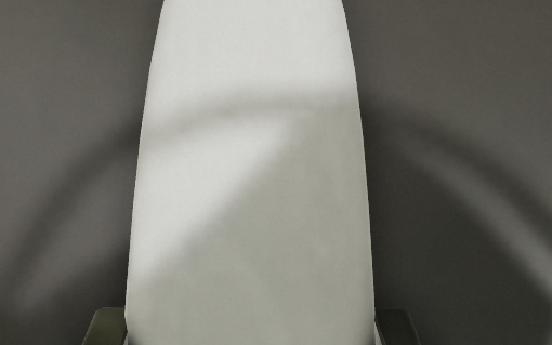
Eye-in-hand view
I want to know how far the spot at pixel column 439, row 30 is from the camera. Measure in mm.
213mm
Tell me if the spot at pixel column 91, row 14 is nearer to the camera than 300mm.
yep
Which is at less depth: the spot at pixel column 142, row 252 or the spot at pixel column 94, row 253?
the spot at pixel column 142, row 252
For the spot at pixel column 340, row 157 and the spot at pixel column 401, row 12, whose distance to the camera is larger?
the spot at pixel column 401, row 12
the camera and the spot at pixel column 301, row 53 more than 120mm apart?
yep
